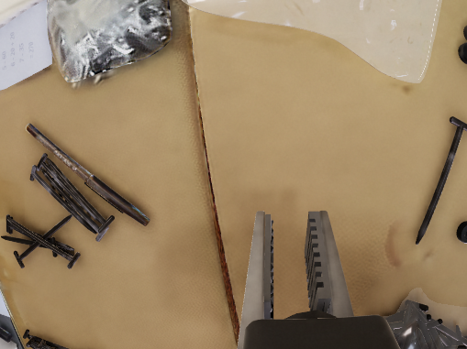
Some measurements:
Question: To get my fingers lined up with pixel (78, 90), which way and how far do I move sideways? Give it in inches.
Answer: 6.9 to the left

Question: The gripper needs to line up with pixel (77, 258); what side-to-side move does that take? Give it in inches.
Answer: 7.3 to the left

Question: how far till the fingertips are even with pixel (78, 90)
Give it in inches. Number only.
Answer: 5.7

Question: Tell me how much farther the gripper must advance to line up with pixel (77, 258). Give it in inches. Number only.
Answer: 2.4

